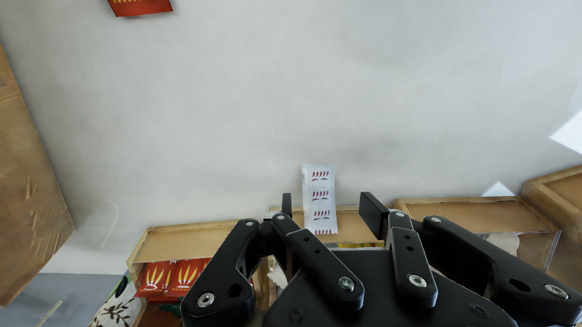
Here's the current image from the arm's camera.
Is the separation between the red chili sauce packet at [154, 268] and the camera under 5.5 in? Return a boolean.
False
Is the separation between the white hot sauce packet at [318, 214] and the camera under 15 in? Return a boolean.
True
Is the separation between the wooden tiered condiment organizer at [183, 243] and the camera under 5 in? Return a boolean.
False
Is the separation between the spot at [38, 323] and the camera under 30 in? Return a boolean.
True
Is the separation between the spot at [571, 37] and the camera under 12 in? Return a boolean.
True
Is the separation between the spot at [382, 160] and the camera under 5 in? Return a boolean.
False
